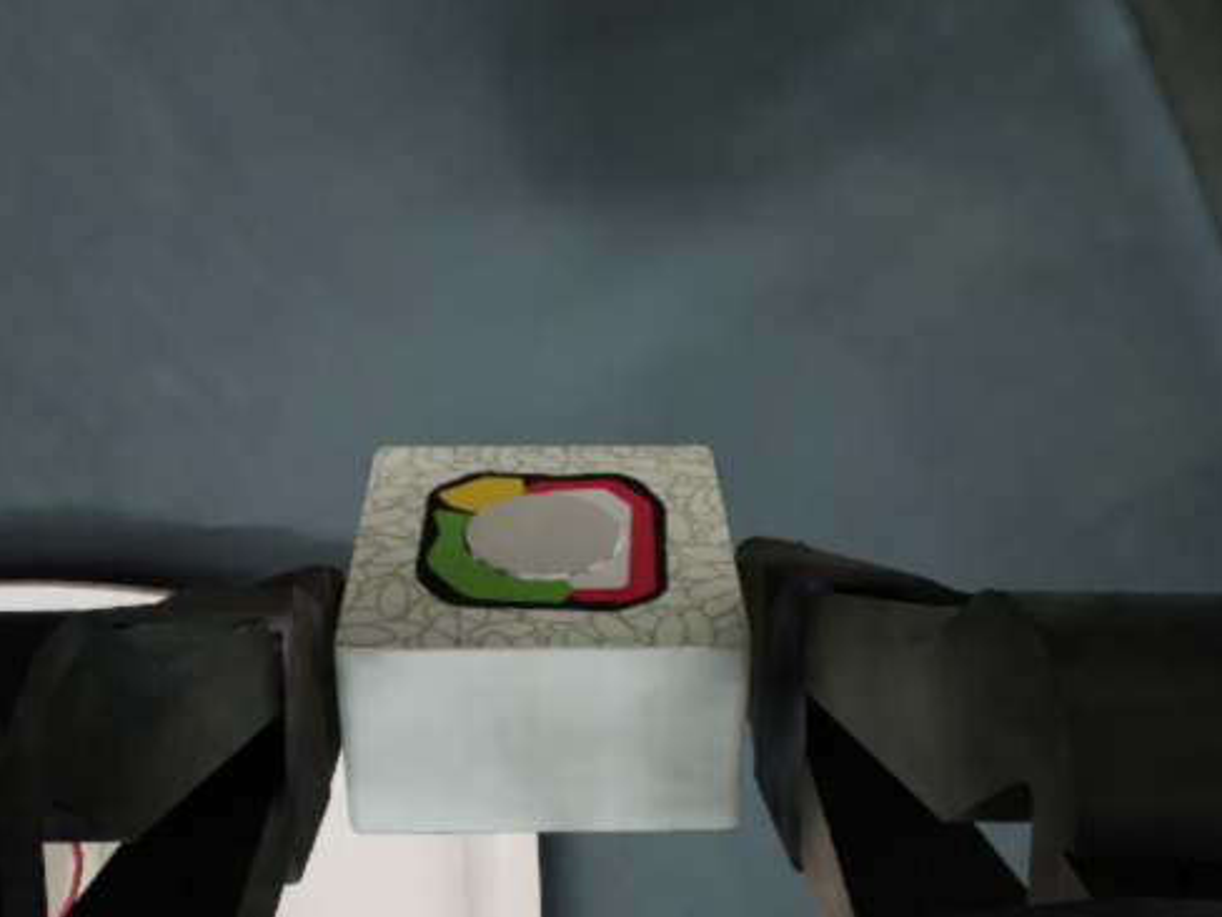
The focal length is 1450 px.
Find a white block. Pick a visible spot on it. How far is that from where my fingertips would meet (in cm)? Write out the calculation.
Where the fingertips would meet: pixel (542, 610), depth ≈ 15.5 cm
White block: pixel (624, 710), depth ≈ 13.1 cm
Forward = object depth − fingertip depth = 13.1 − 15.5 = -2.4 cm
Right of the fingertips ≈ 0.8 cm
Down from the fingertips ≈ 0.5 cm
Distance = √(forward² + right² + down²) = √((-2.4)² + 0.8² + 0.5²) = 2.6 cm
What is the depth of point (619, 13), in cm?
19.5
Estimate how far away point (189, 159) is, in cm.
20.5
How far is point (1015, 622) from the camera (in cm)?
8.2
